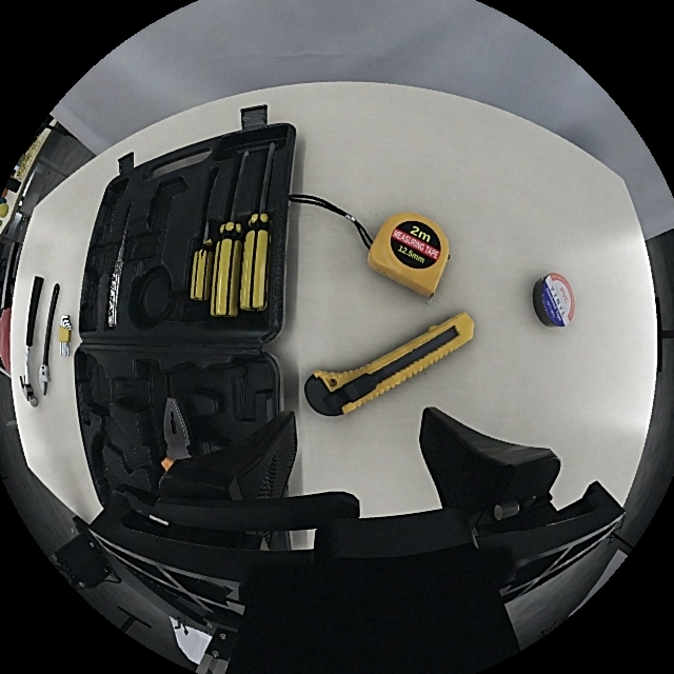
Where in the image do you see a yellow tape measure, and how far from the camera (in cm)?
[417, 257], 17.3 cm

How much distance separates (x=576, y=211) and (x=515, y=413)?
0.275 meters

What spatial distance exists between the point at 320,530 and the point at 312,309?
179mm

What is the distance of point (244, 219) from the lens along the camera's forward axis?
0.593 feet

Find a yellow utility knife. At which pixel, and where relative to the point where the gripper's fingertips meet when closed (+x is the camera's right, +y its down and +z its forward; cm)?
(342, 395), offset (-0.7, 0.0, 6.7)

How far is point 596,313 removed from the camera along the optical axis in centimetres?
18.5

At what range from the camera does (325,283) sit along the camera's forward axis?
0.197 m

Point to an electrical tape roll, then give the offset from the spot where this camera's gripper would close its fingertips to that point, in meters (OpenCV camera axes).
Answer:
(559, 294), offset (0.203, -0.085, 0.053)

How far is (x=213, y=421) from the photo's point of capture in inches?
7.41

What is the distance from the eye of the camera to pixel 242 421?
0.187 metres

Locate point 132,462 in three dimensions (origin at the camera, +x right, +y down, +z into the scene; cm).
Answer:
(-21.6, 13.3, 17.8)

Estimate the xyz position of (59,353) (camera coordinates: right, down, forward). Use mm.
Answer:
(-422, 25, 211)

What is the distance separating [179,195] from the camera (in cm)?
18.0

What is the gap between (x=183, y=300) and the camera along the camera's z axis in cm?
18.8

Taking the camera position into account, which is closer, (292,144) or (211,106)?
(292,144)

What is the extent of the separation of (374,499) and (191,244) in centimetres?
27.4

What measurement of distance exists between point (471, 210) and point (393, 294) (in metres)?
0.120

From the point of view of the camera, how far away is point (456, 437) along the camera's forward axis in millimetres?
78

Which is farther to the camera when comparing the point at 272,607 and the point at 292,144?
the point at 292,144

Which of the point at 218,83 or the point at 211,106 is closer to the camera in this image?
the point at 211,106
